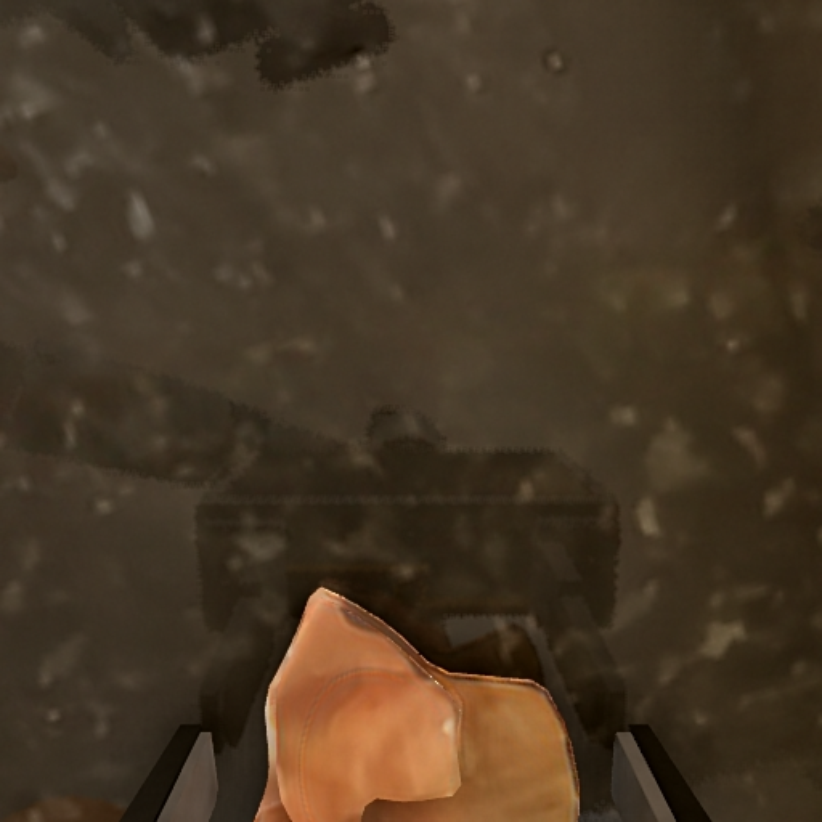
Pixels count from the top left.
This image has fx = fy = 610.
- Where do I need to move, side to side and up and down, to be pointing at the spot at pixel (x=244, y=805)?
[a] left: 4 cm; down: 2 cm
[b] right: 4 cm; down: 2 cm
- [a] left: 4 cm; down: 2 cm
- Which would be closer to the fingertips, the spot at pixel (x=180, y=683) or the spot at pixel (x=228, y=323)?
[a] the spot at pixel (x=228, y=323)
[b] the spot at pixel (x=180, y=683)
- [b] the spot at pixel (x=180, y=683)
